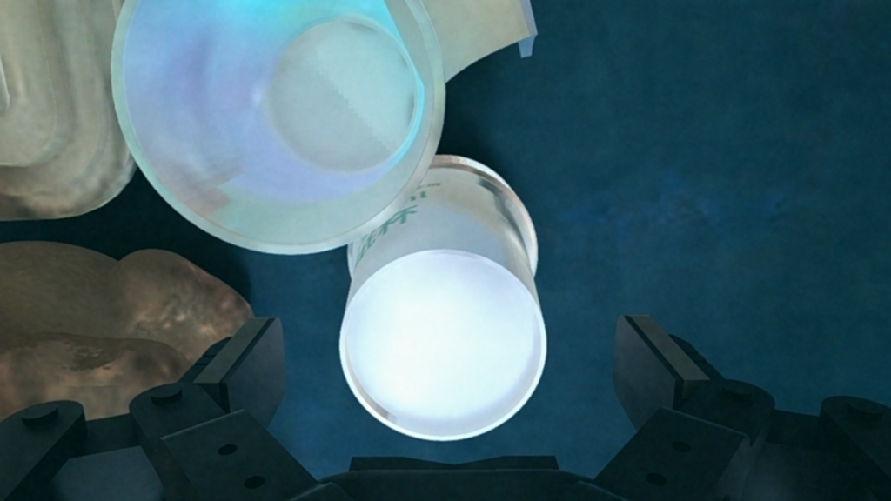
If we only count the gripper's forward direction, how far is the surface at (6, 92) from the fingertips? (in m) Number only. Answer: 0.039
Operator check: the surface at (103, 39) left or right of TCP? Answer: left
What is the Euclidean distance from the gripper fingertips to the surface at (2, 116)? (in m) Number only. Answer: 0.151
